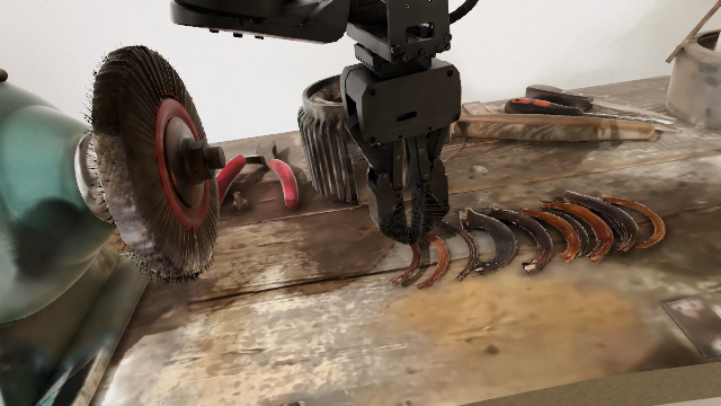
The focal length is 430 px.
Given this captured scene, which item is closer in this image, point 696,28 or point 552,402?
point 552,402

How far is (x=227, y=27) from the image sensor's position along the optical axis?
0.242m

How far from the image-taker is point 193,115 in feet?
1.141

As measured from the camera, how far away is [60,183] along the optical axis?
271 millimetres

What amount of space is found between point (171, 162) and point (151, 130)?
2.6 centimetres

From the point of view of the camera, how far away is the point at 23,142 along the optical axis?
0.264m

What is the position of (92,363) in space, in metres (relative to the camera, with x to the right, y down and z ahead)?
(-0.214, 0.128, 0.345)

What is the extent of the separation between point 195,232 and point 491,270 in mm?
253

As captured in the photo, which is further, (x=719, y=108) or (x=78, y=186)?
(x=719, y=108)

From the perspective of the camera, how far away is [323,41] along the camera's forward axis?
261 mm

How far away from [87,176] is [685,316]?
0.439 m

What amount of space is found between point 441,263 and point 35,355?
33.8cm

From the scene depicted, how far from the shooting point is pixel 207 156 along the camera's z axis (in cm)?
30.4

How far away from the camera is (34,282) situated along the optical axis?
0.927 feet

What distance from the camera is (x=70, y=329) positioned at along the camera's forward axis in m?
0.371

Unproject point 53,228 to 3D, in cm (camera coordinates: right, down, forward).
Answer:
(-19.5, 1.6, 27.4)

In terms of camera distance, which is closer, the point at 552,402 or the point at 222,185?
the point at 552,402
